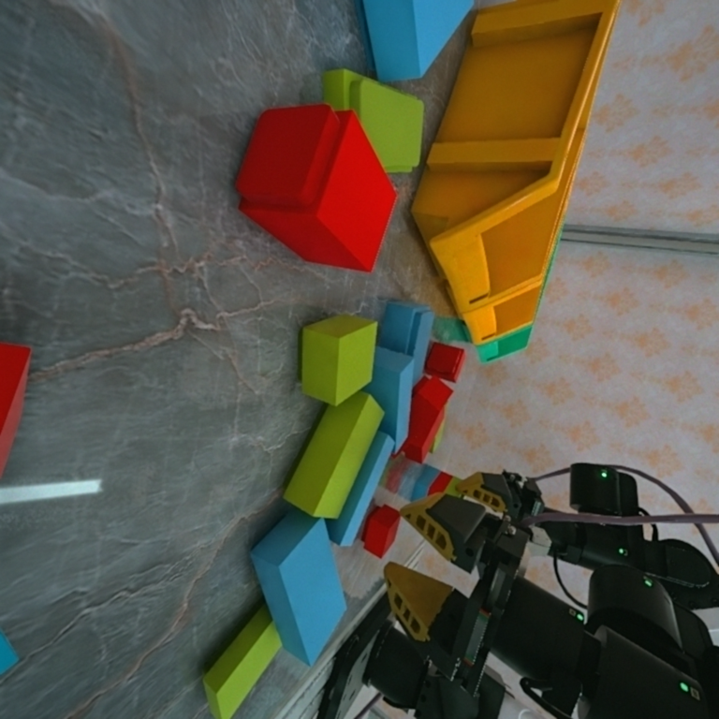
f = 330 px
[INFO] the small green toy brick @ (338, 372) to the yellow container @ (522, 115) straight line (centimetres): 18
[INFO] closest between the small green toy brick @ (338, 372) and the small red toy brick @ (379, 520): small green toy brick
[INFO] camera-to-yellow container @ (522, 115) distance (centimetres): 19
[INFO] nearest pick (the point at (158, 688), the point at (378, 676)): point at (158, 688)
